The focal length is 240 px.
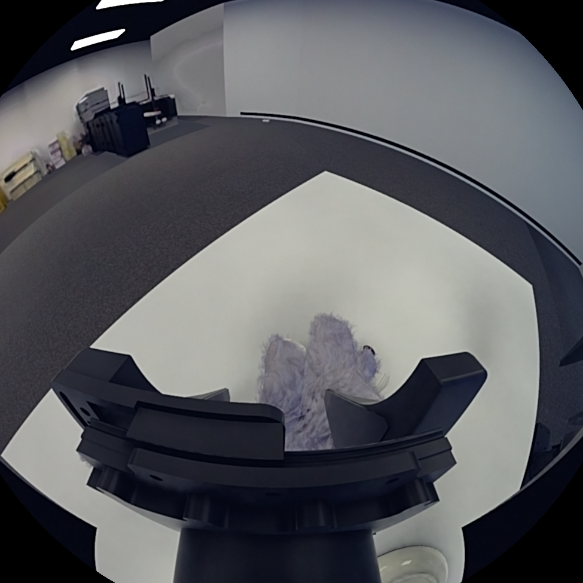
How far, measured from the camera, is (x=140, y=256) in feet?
4.815

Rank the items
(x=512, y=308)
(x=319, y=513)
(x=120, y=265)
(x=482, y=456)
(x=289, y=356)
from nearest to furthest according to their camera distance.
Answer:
(x=319, y=513)
(x=289, y=356)
(x=482, y=456)
(x=512, y=308)
(x=120, y=265)

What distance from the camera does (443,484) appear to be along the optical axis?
214 mm

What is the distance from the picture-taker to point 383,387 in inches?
9.29

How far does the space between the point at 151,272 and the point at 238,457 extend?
163.8 cm

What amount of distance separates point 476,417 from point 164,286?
609 millimetres

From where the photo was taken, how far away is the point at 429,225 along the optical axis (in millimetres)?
581

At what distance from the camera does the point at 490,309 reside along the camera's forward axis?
41.1 cm

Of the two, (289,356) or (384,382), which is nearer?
(289,356)

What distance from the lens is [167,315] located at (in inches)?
14.43

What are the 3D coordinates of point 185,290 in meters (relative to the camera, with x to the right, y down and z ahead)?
(-0.192, -0.001, 0.401)

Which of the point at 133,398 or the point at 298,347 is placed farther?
the point at 298,347

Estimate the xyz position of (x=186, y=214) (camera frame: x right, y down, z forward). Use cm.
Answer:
(-87.7, -64.4, 178.0)

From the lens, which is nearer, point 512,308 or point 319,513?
point 319,513

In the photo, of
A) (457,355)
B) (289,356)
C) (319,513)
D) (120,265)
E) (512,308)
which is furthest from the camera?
(120,265)

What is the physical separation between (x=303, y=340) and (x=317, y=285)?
0.368 feet

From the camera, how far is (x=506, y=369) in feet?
1.053

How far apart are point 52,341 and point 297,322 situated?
5.719 ft

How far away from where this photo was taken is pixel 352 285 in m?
0.429

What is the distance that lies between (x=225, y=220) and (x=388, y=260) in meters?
1.525

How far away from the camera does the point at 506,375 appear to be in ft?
1.028

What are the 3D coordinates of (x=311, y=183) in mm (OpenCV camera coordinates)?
(63, -327, 665)
